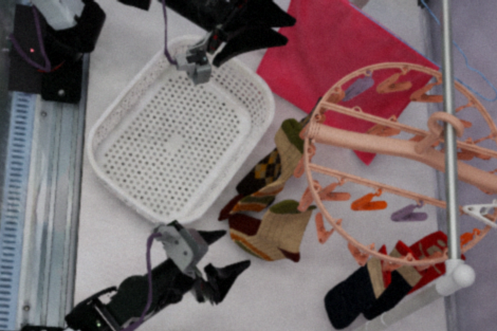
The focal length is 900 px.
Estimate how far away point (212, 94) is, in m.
1.73
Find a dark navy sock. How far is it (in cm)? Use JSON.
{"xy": [369, 280], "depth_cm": 146.3}
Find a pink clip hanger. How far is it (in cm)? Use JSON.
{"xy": [334, 136], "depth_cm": 135.4}
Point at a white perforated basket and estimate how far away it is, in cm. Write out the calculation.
Location: (245, 131)
Edge pixels: (126, 86), (235, 174)
Apparent size = sqrt((235 - 126)^2 + (174 - 86)^2) = 140 px
Real size ≈ 24.5 cm
Distance = focal length * real size / apparent size = 900 * 24.5 / 140 = 157.5 cm
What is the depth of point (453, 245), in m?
1.18
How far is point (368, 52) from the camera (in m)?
1.58
